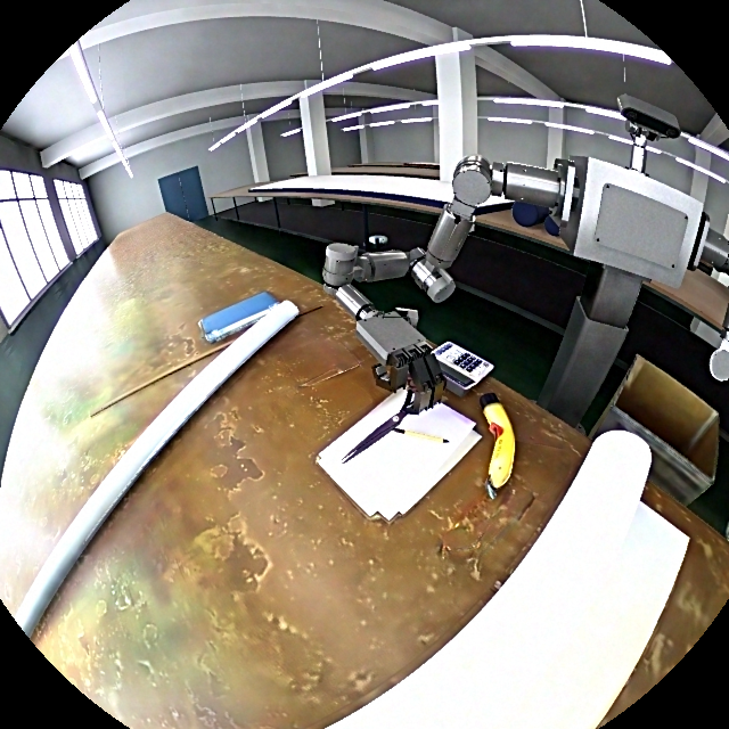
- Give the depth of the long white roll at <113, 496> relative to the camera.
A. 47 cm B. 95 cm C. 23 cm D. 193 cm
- A
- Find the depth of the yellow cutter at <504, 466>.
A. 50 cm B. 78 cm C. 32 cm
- A
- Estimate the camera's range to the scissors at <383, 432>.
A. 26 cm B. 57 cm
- B
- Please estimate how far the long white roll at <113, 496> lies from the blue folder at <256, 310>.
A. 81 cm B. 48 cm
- A
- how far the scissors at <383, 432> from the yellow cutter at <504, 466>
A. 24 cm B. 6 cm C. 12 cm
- A
